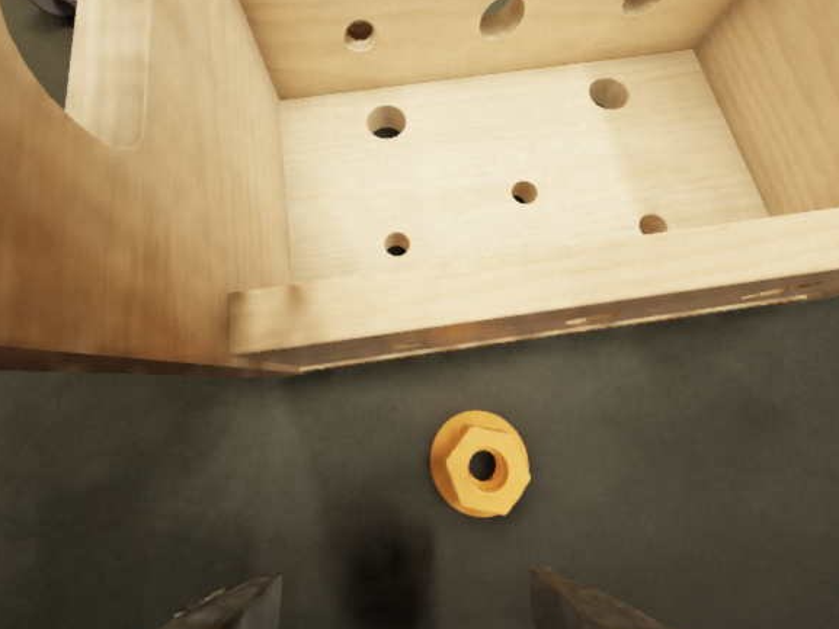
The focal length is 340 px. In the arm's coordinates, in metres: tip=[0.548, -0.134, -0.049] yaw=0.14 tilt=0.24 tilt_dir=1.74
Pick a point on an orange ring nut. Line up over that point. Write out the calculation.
Orange ring nut: pixel (495, 491)
Spot straight below the gripper: (399, 509)
Offset right in the picture ≈ 0.030 m
Offset up in the picture ≈ 0.009 m
Picture right, in the arm's axes = (cos(yaw), sin(yaw)) = (cos(0.14), sin(0.14)) = (0.990, 0.140)
Picture up, in the arm's axes = (-sin(yaw), cos(yaw)) = (-0.140, 0.990)
Move = offset right * picture right + offset up * picture up = 0.030 * (0.990, 0.140) + 0.009 * (-0.140, 0.990) = (0.028, 0.013) m
Goal = tip + move = (0.548, -0.134) + (0.028, 0.013) = (0.576, -0.121) m
Length of the move = sqrt(0.028^2 + 0.013^2) = 0.031 m
Lined up to begin with (within 0.02 m)? 0.031 >= 0.02, so no
